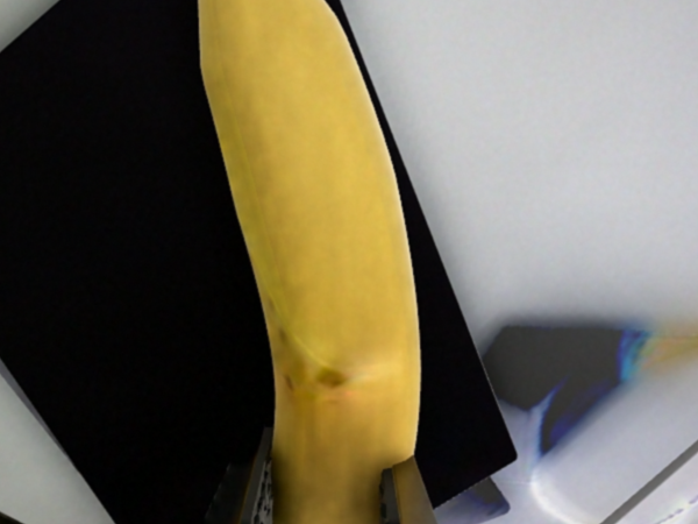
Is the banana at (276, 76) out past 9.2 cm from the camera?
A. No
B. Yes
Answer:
B.
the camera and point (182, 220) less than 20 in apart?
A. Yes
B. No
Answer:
A.
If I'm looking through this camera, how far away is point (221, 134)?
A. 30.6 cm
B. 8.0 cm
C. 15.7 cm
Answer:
C.
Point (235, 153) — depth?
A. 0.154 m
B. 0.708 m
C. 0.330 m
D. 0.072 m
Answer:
A.
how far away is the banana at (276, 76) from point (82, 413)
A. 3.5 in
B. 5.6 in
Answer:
B.
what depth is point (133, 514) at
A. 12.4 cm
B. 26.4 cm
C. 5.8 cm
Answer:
B.
